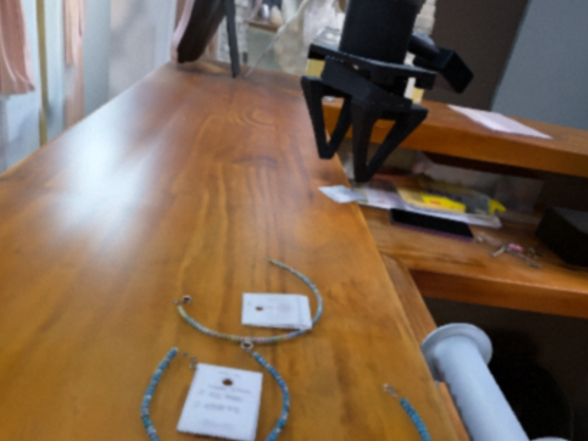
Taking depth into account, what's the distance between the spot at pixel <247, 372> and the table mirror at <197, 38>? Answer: ~84.4 cm
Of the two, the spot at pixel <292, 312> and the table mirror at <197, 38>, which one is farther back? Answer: the table mirror at <197, 38>
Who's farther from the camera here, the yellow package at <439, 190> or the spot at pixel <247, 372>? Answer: the yellow package at <439, 190>
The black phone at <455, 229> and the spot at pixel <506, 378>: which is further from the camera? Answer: the spot at pixel <506, 378>
